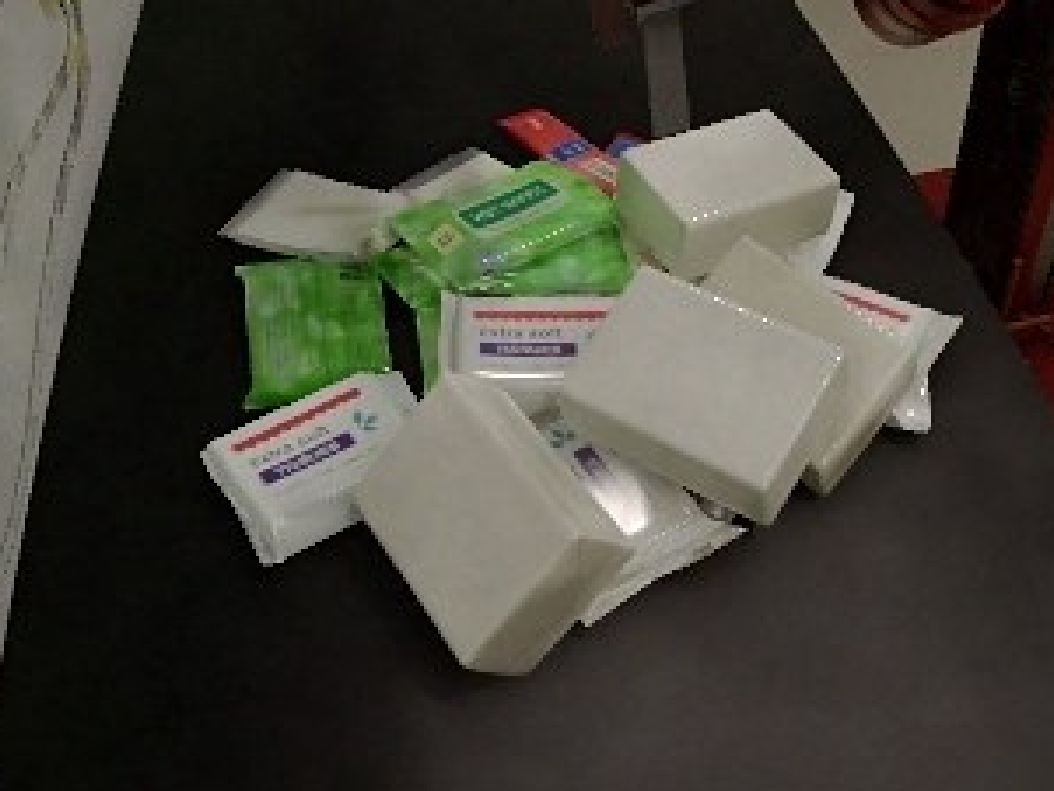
- deeper of the white flat packet near (295, 211) and the white rectangular block near (446, 519): the white flat packet
- the white rectangular block near (446, 519) width across: 128 mm
